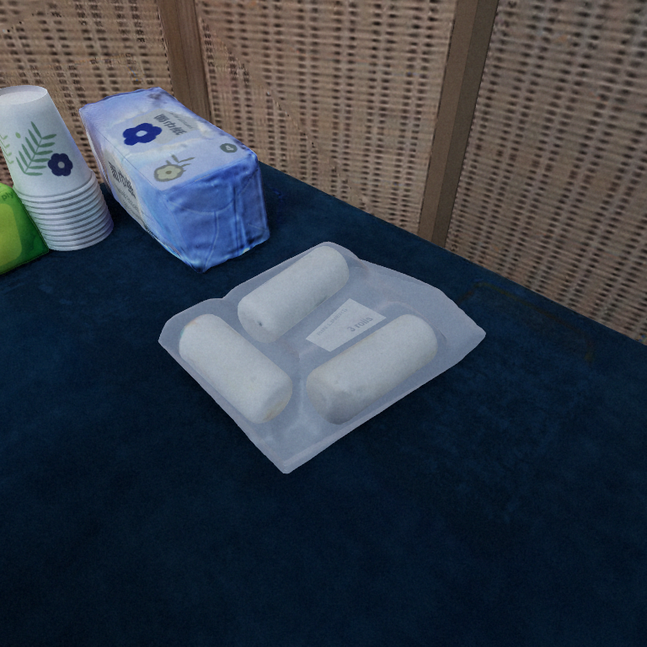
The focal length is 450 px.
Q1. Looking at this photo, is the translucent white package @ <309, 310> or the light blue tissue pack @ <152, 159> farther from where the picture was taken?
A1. The light blue tissue pack

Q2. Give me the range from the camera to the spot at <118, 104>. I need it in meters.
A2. 0.484 metres

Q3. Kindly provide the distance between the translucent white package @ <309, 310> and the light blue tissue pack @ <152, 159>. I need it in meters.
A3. 0.211 metres

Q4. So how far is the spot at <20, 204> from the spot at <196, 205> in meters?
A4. 0.175 metres

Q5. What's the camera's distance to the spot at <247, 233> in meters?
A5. 0.462 metres

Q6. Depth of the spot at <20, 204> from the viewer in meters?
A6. 0.429 metres

